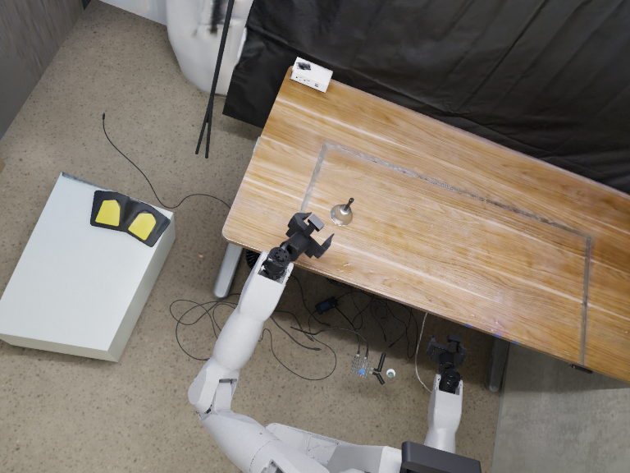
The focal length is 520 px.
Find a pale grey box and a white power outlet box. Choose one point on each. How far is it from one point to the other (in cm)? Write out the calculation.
Pale grey box: pixel (81, 271), depth ~ 203.3 cm
White power outlet box: pixel (311, 74), depth ~ 185.7 cm
Offset in the image plane ~ 114.8 cm
Depth offset = 203.3 - 185.7 = 17.6 cm
Total distance = sqrt(offset in the image plane**2 + depth offset**2) = sqrt(114.8**2 + 17.6**2) = 116.1 cm
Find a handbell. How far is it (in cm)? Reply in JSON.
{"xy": [343, 215], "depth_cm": 168.8}
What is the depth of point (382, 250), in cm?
172.2
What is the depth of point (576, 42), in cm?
153.6
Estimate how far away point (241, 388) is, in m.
2.305
